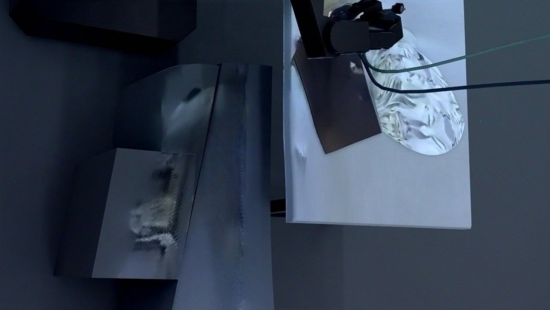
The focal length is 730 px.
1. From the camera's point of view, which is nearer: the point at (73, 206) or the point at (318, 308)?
The point at (73, 206) is nearer.
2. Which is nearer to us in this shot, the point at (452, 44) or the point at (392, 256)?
The point at (452, 44) sits closer.
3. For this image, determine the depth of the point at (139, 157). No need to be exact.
Roughly 2.3 metres from the viewpoint.
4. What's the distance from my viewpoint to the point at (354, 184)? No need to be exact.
Looks like 2.3 metres.
